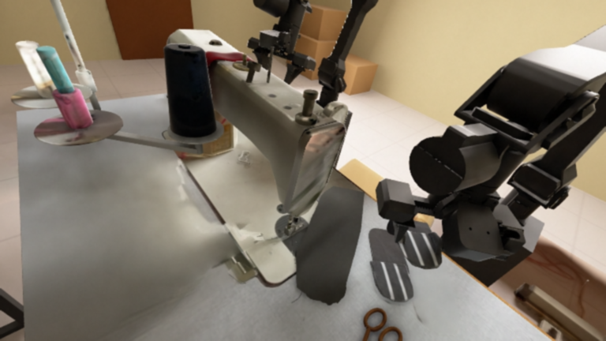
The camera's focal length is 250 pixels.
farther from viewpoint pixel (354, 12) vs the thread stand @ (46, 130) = pixel (354, 12)
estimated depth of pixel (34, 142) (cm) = 53.7
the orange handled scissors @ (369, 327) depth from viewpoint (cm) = 34.5
